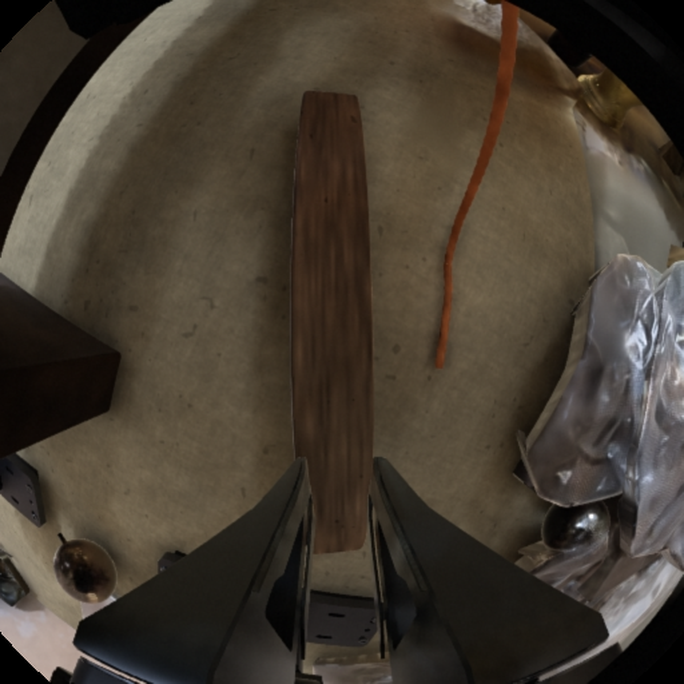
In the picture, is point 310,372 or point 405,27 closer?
point 310,372

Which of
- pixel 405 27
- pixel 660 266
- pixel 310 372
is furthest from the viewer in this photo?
pixel 660 266

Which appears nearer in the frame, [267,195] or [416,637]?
[416,637]

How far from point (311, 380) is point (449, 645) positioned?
0.123 metres

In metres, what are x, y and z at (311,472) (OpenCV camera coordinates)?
(-0.015, 0.063, 0.140)

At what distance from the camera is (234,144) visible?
0.181 m

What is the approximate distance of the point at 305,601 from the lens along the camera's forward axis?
62mm

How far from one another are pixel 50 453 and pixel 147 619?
30.0 centimetres

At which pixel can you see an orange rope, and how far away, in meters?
(466, 201), 0.144 meters

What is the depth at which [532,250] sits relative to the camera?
7.84 inches

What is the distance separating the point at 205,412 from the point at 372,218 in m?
0.170

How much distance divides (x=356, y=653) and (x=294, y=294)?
37.1 centimetres

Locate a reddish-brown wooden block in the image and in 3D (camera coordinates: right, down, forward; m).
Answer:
(318, 279), at (-0.011, -0.029, 0.144)

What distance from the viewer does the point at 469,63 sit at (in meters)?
0.187

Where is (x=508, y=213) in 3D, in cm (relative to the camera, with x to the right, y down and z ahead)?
(12.6, -9.7, 19.6)

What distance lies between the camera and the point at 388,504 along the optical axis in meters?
0.062

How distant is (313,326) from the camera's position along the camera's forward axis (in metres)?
0.143

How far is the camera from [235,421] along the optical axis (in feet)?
0.630

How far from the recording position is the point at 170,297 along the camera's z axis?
184 millimetres

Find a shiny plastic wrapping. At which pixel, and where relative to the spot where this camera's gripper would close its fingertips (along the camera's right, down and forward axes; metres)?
[588,386], offset (0.155, -0.015, 0.055)
